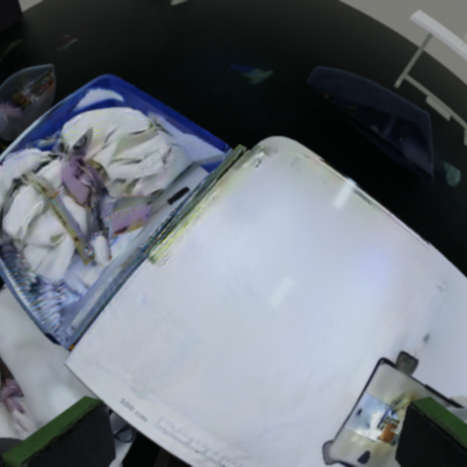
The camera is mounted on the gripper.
Is the gripper more to the left than the flat rectangular plate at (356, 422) is? -> yes
If the end effector travels 50 centimetres straight along where it's pointed, does it stop short of the point at (135, 226)? -> no
sideways and vertical correction to aim the gripper at the point at (135, 226) in centimetres? Answer in a sentence. -> Jog 21.8 centimetres left and 11.6 centimetres up.
Fingertips to the point at (341, 450), what's the distance in centimetres? Tell me briefly. -> Around 38.8 centimetres to the point at (341, 450).
Q: lateral offset of the point at (133, 261) from the end effector's fingertips. Give it in centimetres. Tell me briefly. -> 18.3 centimetres left, approximately.
How far is the point at (133, 261) in front of your fingers, counting only the gripper's forward direction in centimetres? Tell me briefly. -> Roughly 29.9 centimetres ahead of the tips.
